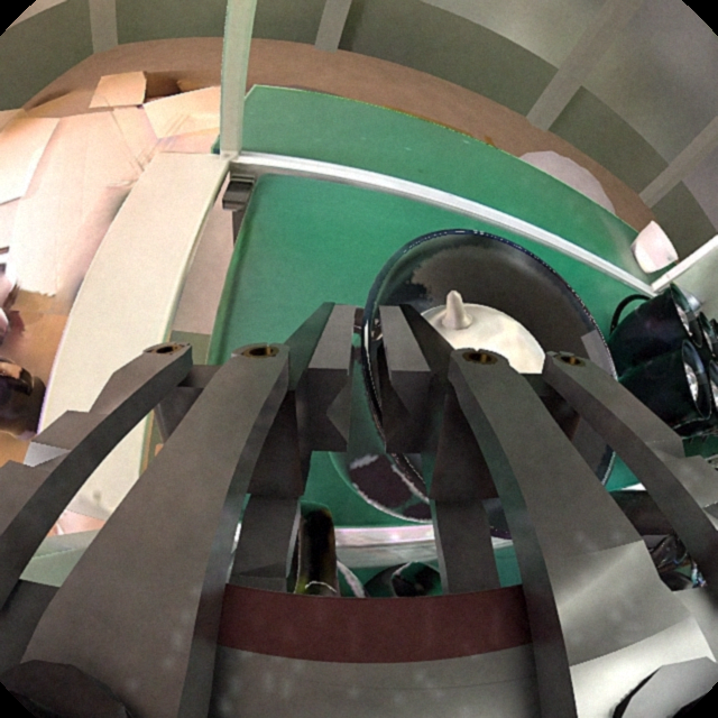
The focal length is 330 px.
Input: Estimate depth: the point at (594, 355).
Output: Somewhere near 0.140 m.
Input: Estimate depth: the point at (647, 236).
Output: Somewhere near 0.702 m.
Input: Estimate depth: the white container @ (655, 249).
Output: Somewhere near 0.687 m.
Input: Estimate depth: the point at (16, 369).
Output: Somewhere near 0.303 m.
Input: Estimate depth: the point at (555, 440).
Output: Somewhere near 0.029 m.
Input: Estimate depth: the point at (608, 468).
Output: Somewhere near 0.108 m.
